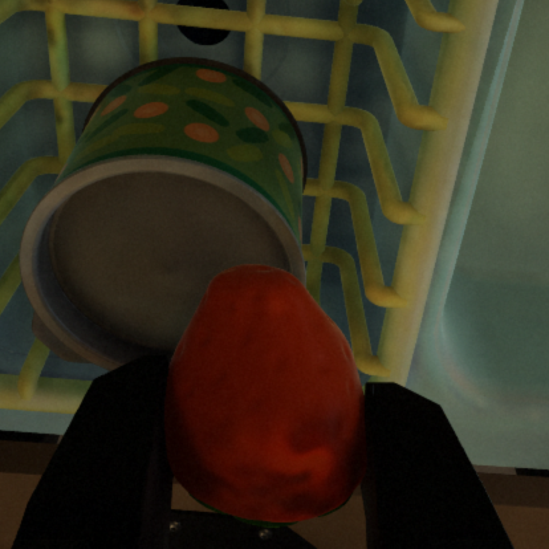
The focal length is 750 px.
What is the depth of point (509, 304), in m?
0.248
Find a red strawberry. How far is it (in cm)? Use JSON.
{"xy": [279, 463], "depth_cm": 11.7}
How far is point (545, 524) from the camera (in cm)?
41.2
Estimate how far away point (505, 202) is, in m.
0.244
